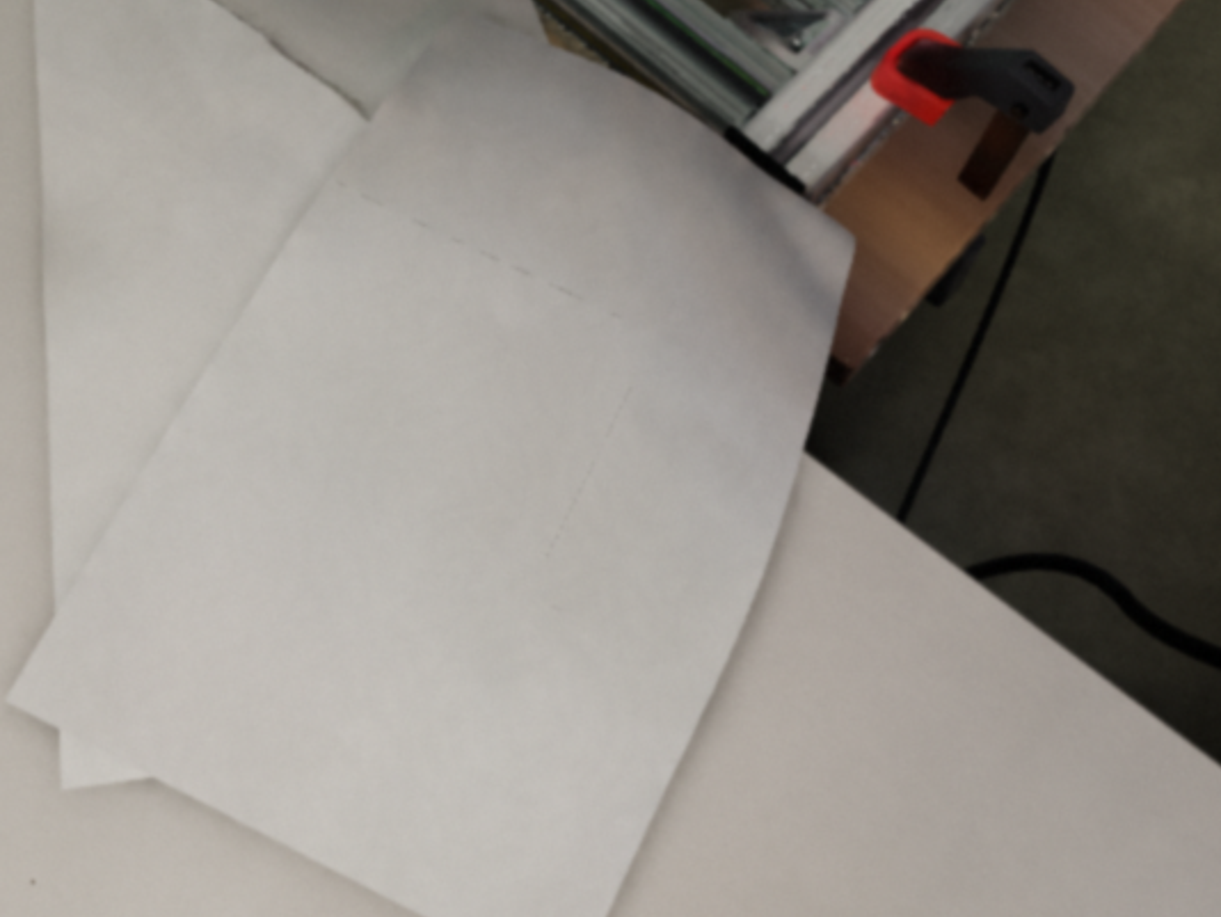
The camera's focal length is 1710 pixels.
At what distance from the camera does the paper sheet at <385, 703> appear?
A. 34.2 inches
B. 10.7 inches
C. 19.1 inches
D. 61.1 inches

C

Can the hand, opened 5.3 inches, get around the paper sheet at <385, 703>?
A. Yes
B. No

B

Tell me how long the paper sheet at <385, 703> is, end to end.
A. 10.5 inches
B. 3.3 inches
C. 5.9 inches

A

